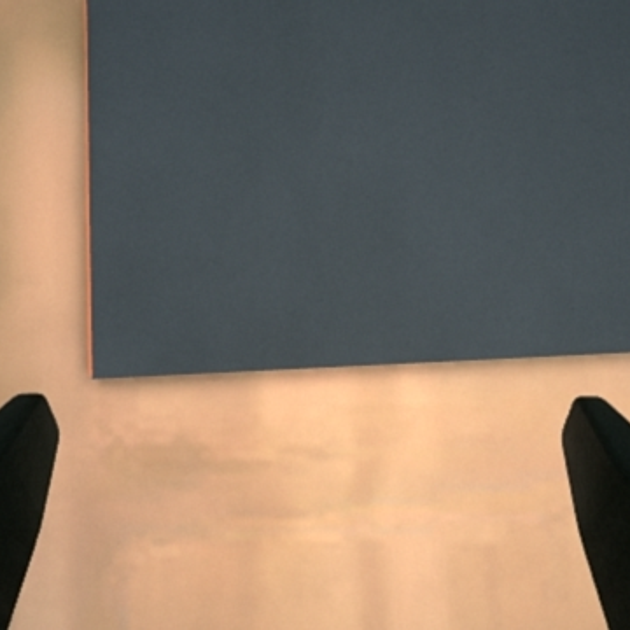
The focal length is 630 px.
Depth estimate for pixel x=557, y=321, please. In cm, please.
Around 33.1 centimetres.

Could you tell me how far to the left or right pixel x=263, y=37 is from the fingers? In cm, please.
3.0 centimetres to the left.

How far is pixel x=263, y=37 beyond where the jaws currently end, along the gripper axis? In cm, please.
Around 27.1 centimetres.

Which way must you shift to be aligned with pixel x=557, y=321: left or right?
Right.

